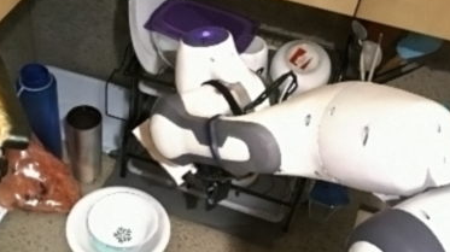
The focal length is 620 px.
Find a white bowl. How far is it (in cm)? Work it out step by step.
Position in the image: (121, 224)
Edge pixels: (101, 242), (145, 198)
Apparent span = √((145 - 101)² + (242 - 198)²) = 62 px
True span ≈ 13.7 cm
Depth = focal length · true span / apparent span = 620 · 13.7 / 62 = 137.0 cm
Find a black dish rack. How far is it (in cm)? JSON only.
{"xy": [132, 65], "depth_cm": 126.7}
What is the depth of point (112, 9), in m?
1.53
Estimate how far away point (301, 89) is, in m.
1.20
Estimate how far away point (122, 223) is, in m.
1.39
